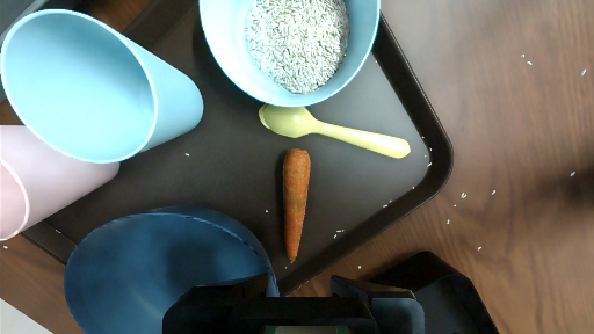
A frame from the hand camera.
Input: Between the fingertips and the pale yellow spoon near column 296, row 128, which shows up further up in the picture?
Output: The pale yellow spoon near column 296, row 128.
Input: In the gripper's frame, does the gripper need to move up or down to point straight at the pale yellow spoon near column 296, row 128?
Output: Up.
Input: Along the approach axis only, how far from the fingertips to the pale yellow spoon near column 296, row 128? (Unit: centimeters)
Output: 3.2 cm.
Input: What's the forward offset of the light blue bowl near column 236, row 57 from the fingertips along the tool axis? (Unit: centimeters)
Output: 0.6 cm.
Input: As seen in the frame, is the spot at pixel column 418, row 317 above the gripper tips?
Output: No.
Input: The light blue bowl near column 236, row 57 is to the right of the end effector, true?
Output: No.
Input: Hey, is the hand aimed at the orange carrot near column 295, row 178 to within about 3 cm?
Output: No.
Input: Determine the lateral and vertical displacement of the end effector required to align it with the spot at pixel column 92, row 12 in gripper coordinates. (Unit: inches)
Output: 7.0 in to the left; 8.8 in up.
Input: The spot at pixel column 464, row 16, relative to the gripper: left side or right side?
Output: Right.
